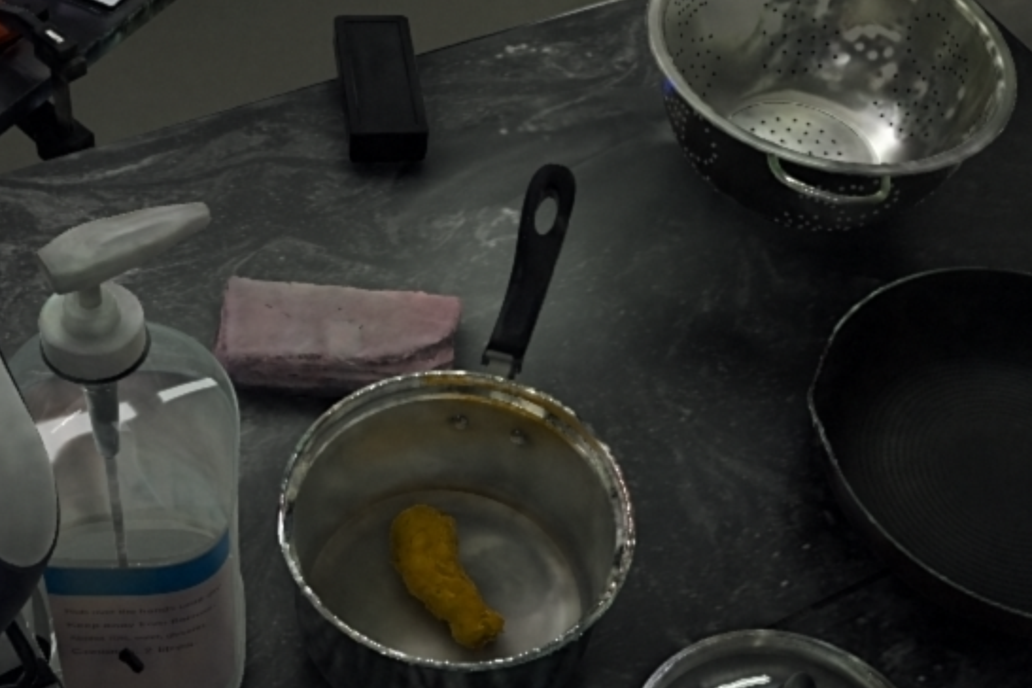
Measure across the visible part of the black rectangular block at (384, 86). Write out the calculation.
Actual span ≈ 5.5 cm
Opposite edges: (340, 93), (419, 82)
Span in the image = √((419 − 340)² + (93 − 82)²) = 80 px
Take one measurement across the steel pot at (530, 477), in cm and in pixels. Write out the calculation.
Actual span ≈ 16.5 cm
Opposite edges: (280, 489), (596, 433)
Span in the image = √((596 − 280)² + (489 − 433)²) = 321 px
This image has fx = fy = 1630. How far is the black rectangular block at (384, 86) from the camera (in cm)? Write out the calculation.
Distance from the camera = focal length × actual span ÷ span in the image = 1630 × 5.5 ÷ 80 = 112.1 cm
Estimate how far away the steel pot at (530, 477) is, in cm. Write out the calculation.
Distance from the camera = focal length × actual span ÷ span in the image = 1630 × 16.5 ÷ 321 = 83.8 cm
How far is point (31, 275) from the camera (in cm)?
99.5
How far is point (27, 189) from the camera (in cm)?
104.0
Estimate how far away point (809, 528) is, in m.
0.949
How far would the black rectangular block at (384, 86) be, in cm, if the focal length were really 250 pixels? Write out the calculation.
Distance from the camera = focal length × actual span ÷ span in the image = 250 × 5.5 ÷ 80 = 17.2 cm
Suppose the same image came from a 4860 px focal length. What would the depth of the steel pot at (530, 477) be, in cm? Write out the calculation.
Distance from the camera = focal length × actual span ÷ span in the image = 4860 × 16.5 ÷ 321 = 249.8 cm
